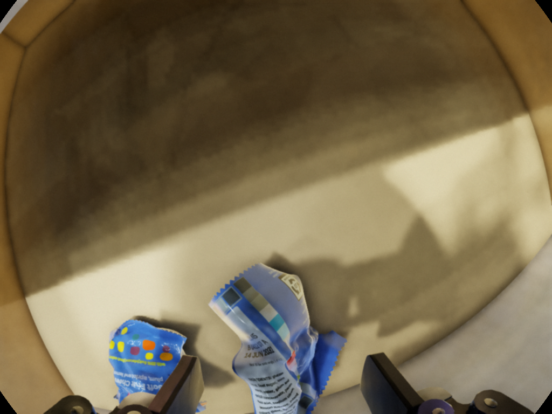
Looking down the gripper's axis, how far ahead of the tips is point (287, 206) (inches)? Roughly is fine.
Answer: About 1 inch.
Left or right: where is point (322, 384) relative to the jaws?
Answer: Right.
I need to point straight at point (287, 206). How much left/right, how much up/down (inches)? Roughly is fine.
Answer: Right 0 inches, up 3 inches.
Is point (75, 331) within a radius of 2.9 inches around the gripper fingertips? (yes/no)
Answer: No.
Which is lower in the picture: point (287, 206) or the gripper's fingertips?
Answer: In the picture, the gripper's fingertips appear lower than point (287, 206).
